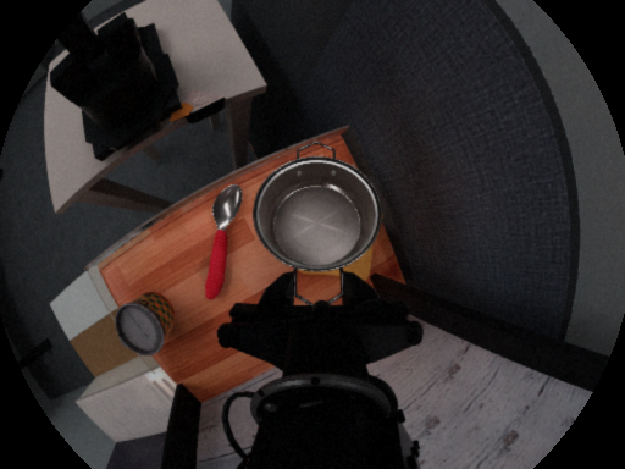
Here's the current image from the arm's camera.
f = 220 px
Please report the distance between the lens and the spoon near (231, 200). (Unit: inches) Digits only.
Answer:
10.3
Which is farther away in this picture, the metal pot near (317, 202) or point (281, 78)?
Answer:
point (281, 78)
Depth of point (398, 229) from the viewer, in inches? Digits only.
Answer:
12.5
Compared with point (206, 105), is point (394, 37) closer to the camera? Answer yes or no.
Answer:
Yes
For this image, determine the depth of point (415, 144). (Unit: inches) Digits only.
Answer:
8.3
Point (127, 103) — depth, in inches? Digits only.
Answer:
6.2
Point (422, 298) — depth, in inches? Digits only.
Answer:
8.7
